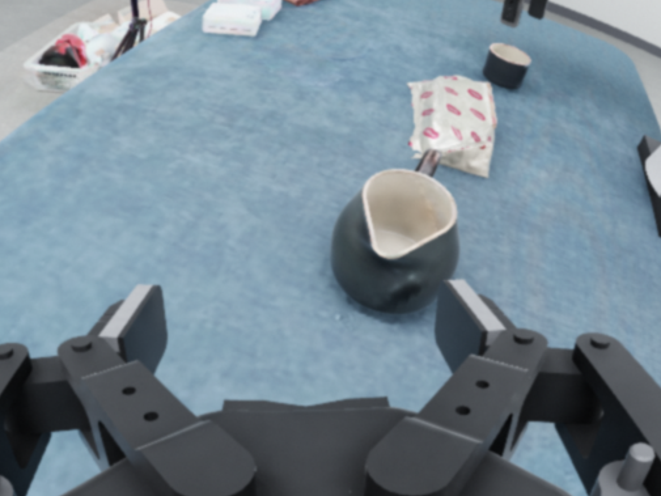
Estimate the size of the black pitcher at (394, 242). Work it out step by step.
True size ≈ 9.3 cm
Edges: (376, 174), (414, 312)
Size in the image = √((414 − 376)² + (312 − 174)²) = 143 px
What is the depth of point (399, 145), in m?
0.457
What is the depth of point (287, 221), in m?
0.375
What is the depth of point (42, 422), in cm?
9.6
